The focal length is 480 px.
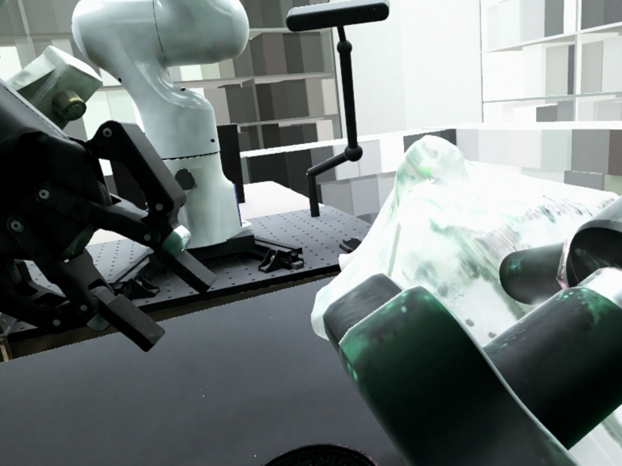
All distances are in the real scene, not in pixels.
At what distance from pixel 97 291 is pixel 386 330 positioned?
0.906ft

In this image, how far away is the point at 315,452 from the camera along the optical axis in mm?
311

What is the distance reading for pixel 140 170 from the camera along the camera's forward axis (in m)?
0.276

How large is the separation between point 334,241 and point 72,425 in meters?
0.540

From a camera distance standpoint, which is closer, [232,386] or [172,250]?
[172,250]

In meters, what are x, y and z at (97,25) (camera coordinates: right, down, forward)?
(-0.301, -0.295, 0.712)

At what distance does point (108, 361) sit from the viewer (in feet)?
1.812

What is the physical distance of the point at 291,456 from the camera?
1.020 ft

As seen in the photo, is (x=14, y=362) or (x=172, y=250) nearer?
(x=172, y=250)

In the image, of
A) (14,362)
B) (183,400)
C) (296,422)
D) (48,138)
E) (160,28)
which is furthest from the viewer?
(160,28)

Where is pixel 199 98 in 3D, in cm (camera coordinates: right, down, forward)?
(-17.3, -21.2, 77.3)

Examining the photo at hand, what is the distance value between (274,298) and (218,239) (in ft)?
0.584

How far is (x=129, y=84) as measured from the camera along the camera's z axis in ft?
2.449

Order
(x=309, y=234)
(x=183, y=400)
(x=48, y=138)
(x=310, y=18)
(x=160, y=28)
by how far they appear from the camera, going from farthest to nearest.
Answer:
(x=309, y=234), (x=310, y=18), (x=160, y=28), (x=183, y=400), (x=48, y=138)

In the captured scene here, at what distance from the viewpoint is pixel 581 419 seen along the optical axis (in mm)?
79

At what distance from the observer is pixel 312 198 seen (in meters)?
1.101

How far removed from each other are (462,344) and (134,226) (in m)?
0.250

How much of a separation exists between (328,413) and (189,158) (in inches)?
19.42

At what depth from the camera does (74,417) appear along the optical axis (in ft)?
1.488

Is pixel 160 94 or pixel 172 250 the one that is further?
pixel 160 94

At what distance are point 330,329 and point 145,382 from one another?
1.490 feet

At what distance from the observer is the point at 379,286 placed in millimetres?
96

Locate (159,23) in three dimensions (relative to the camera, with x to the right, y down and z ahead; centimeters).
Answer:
(-21.6, -30.1, 71.4)
